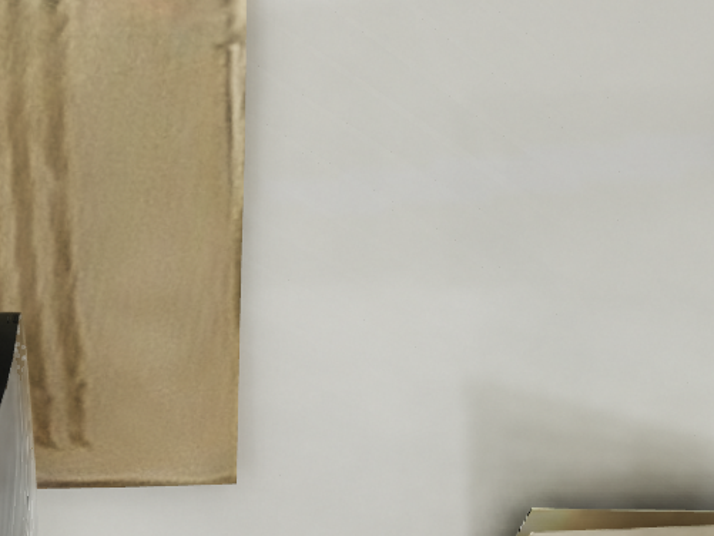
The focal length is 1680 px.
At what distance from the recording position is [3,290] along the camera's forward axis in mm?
163

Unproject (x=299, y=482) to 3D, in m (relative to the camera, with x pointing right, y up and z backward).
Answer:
(-0.006, -0.023, -0.180)

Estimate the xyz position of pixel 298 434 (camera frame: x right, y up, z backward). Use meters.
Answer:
(-0.006, -0.018, -0.177)

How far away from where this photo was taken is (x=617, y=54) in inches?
6.32

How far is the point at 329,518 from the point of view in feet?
0.60

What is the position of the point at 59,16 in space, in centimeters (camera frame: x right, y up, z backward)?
(-2.8, 2.3, -15.4)

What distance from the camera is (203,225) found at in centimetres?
16.4

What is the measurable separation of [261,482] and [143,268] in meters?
0.03

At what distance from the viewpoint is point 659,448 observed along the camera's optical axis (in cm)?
18.0

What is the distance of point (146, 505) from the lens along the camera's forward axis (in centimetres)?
18.0

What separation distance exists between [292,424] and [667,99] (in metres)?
0.05

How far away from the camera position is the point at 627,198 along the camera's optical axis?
16.7 cm

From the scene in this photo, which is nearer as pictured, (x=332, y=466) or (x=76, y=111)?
(x=76, y=111)

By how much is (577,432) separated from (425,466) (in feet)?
0.05

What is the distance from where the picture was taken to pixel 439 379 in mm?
175

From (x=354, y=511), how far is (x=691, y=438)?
3.7 cm

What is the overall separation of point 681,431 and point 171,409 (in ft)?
0.18

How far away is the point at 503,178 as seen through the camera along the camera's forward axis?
0.543 feet
